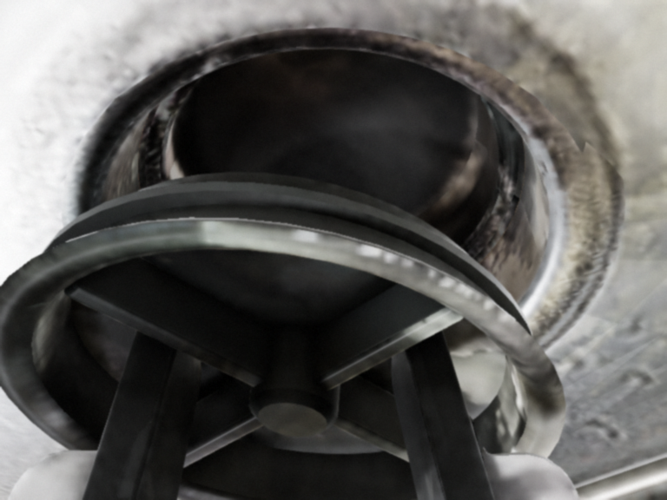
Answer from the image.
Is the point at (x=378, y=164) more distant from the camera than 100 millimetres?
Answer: yes
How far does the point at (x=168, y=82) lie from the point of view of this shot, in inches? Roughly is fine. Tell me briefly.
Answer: Seen from the camera, the point at (x=168, y=82) lies at a depth of 4 inches.
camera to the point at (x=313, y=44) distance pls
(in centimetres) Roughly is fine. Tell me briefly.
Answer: From where the picture was taken, the point at (x=313, y=44) is about 10 centimetres away.
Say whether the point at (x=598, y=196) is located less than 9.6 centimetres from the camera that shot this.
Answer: no
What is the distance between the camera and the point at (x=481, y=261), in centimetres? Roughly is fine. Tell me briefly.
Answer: From where the picture was taken, the point at (x=481, y=261) is about 16 centimetres away.
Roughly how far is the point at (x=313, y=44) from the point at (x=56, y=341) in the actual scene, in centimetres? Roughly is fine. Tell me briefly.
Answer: Going straight from the point at (x=313, y=44) to the point at (x=56, y=341) covers 6 centimetres.
